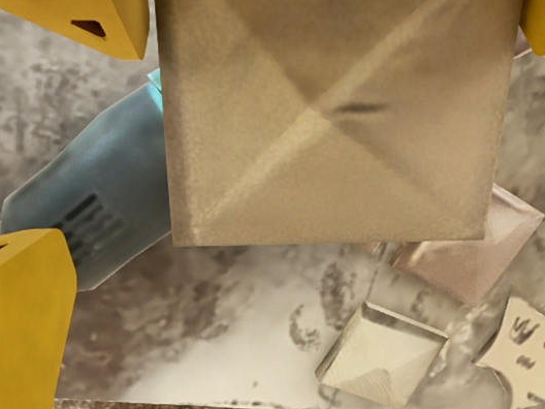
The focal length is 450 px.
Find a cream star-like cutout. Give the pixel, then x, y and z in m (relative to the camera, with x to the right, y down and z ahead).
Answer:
(531, 379), at (0.195, 0.132, 0.350)

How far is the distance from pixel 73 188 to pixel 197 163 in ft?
0.37

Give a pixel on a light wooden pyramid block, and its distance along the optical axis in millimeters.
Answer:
[395, 359], 308 millimeters

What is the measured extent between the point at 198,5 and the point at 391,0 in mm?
36

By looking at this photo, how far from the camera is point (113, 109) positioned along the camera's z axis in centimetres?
18.9

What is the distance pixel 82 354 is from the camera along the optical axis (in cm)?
27.3

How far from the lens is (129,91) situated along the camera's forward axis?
0.23m

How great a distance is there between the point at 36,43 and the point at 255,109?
6.87 inches

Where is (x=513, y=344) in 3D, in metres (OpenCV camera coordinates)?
(0.174, 0.101, 0.334)

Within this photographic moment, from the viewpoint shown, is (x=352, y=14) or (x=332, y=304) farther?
(x=332, y=304)

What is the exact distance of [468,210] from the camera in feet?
0.34

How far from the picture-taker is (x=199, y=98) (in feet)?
0.30

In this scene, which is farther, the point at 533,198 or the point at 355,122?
the point at 533,198

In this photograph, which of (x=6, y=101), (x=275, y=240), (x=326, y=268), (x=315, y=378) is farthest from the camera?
(x=315, y=378)

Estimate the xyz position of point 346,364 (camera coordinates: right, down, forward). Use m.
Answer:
(0.049, 0.106, 0.303)

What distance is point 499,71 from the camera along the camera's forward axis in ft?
0.30

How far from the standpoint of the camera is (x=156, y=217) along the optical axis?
7.76 inches

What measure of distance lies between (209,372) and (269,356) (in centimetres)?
4.1

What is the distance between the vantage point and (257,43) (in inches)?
3.29
